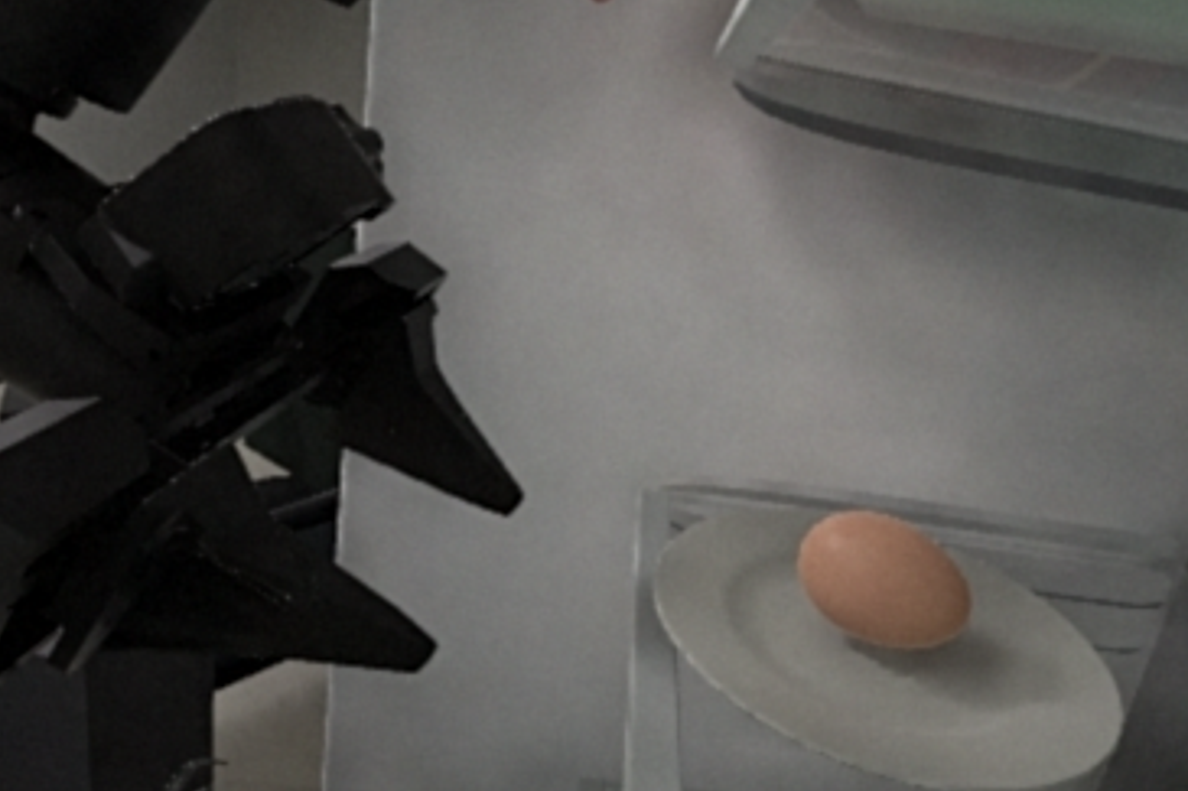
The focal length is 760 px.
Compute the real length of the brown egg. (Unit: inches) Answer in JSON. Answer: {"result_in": 2.3}
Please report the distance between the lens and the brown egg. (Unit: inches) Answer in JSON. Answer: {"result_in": 9.6}
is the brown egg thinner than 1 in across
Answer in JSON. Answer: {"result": false}
